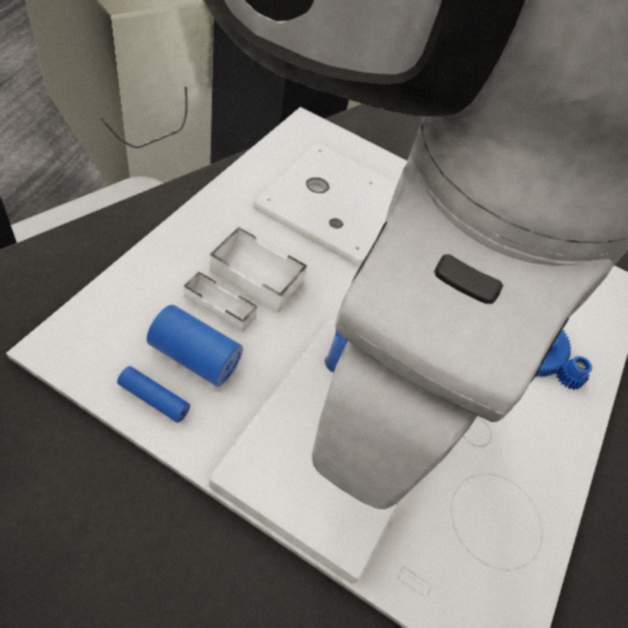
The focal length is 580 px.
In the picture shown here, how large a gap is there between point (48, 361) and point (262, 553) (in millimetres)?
192

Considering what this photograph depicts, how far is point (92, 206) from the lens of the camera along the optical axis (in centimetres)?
118.8

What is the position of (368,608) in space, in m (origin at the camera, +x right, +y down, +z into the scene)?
(0.032, 0.173, 0.340)

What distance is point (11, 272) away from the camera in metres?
0.44

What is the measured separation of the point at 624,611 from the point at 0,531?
0.38 metres

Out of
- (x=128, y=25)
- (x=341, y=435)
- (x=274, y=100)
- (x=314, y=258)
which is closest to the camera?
(x=341, y=435)

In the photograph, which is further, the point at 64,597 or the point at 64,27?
the point at 64,27

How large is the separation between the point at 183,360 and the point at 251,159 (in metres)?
0.24

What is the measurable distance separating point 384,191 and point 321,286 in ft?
0.42

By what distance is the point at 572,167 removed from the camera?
0.541 feet

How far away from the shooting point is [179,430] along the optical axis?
37.9 cm

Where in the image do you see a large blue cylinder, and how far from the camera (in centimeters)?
(180, 334), 38.6 centimeters

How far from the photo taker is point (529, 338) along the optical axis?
0.589ft

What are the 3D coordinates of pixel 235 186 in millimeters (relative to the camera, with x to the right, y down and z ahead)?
(-72, -115, 525)

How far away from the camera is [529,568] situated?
0.36 metres

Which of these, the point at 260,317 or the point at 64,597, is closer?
the point at 64,597

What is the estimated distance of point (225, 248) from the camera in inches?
18.17

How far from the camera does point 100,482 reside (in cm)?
35.8

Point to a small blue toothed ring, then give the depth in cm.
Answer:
(571, 372), 44.4 cm
